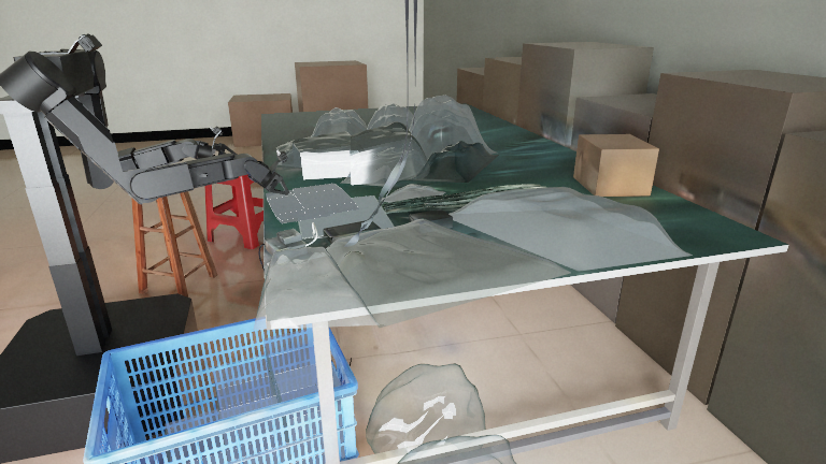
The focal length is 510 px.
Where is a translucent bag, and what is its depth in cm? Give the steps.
Position in the image: (568, 222)
Endpoints: (471, 201), (679, 257)
Apparent span = √((679 − 471)² + (257 − 201)²) = 215 px
Physical span ≈ 58.8 cm
Distance = focal length × physical span ÷ apparent span = 510 × 58.8 ÷ 215 = 139.5 cm
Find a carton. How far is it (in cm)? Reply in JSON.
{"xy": [544, 82], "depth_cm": 271.3}
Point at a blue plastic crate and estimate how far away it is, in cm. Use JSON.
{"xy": [117, 390], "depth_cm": 157.0}
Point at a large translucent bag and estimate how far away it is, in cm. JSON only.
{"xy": [429, 275], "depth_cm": 119.4}
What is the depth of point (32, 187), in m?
1.561
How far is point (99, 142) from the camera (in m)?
1.411
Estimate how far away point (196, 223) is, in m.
2.676
